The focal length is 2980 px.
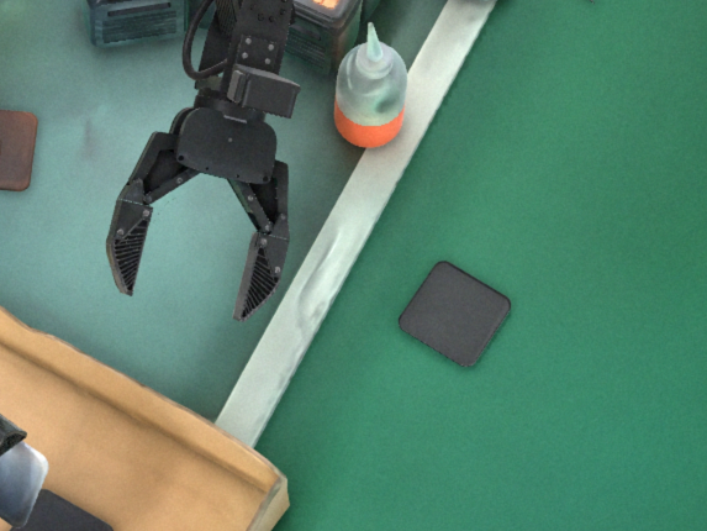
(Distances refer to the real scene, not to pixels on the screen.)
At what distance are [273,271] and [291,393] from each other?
20.3 cm

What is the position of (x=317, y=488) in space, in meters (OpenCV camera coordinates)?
(-0.029, 0.182, 2.437)

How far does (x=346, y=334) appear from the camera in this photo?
2.49 meters

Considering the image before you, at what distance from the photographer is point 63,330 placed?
2469 millimetres

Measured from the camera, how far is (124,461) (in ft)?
7.94

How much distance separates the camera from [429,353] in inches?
98.01

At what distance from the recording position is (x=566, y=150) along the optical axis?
257.2 centimetres

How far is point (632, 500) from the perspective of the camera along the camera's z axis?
244.8cm

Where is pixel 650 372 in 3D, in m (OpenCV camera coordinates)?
(0.249, 0.089, 2.495)

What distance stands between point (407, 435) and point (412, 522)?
0.249ft

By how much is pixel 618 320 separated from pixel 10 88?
0.56 m

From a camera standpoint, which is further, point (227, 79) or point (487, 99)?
point (487, 99)

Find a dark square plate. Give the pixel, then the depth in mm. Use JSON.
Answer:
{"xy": [455, 299], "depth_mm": 2508}

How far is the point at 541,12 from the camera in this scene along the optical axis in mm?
2624

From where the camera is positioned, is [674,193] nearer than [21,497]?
No

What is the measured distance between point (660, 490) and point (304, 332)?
1.057 ft

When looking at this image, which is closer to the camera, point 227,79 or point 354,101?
point 227,79

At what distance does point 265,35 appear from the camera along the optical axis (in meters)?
2.24

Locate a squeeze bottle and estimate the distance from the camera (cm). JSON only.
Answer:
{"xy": [368, 105], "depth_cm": 247.9}
